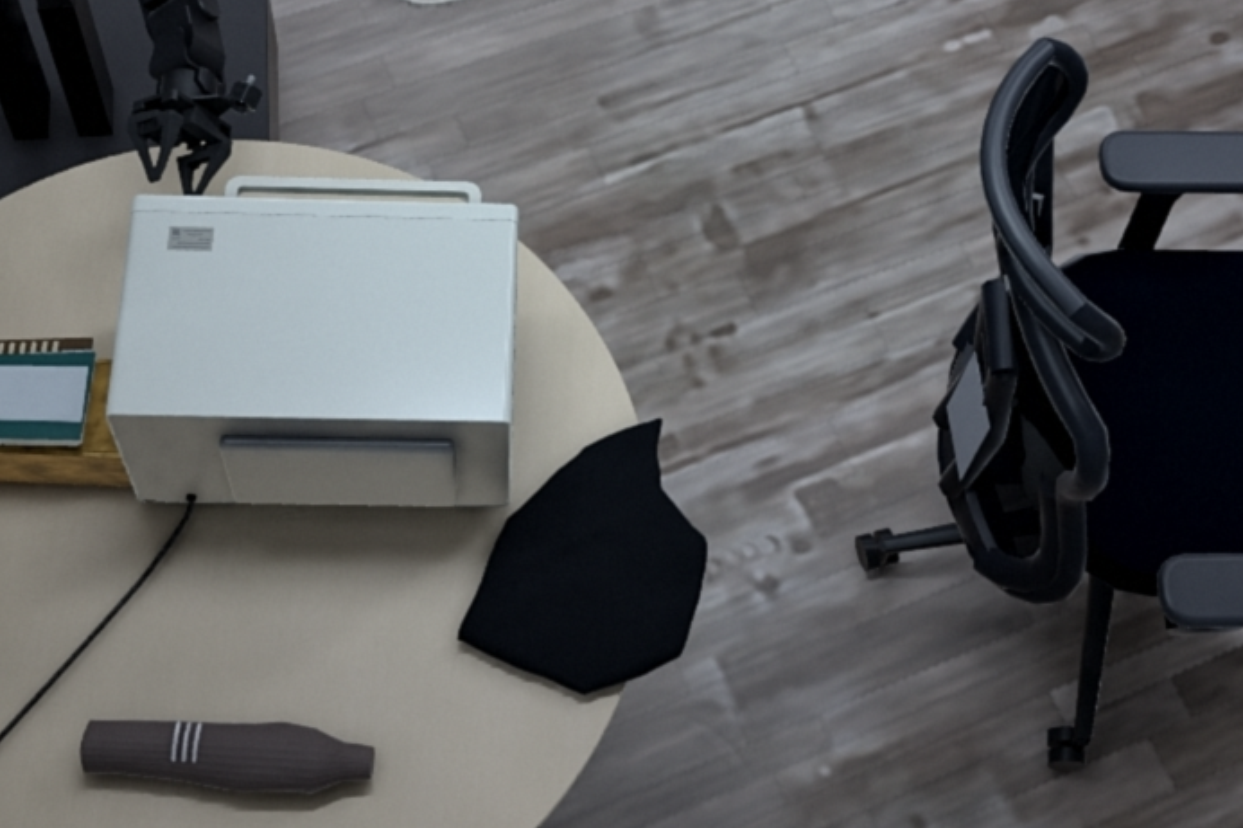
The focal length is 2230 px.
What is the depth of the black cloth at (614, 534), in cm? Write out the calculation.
Real size: about 33.4 cm
Endpoints: (553, 681), (662, 421)
Size in pixels = sqrt((662 - 553)^2 + (681 - 421)^2) = 282 px
Depth = focal length * real size / size in pixels = 2230 * 33.4 / 282 = 264.1 cm
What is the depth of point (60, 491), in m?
2.552
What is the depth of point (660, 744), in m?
3.211
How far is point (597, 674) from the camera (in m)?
2.472
